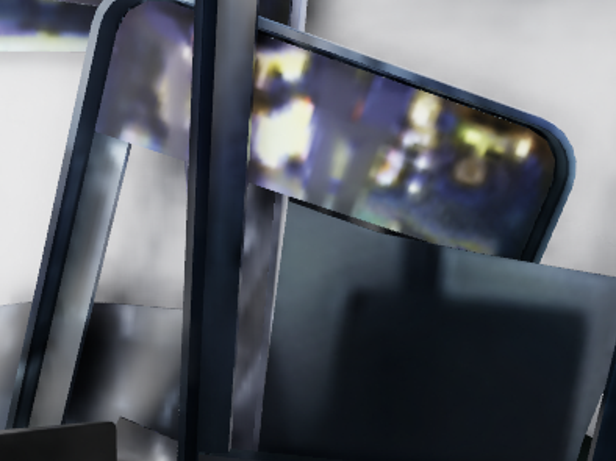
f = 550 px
Estimate the camera's range to pixel [524, 443]. A rough figure will do.

9 cm

What's the 3D distance pixel [91, 17] to pixel [444, 116]? A rough figure will do.

7 cm

How far away from the viewer does pixel [30, 339] sit? A rough figure will do.

10 cm

What's the z-distance of pixel [444, 116] from the camera? A rough figure will do.

8 cm

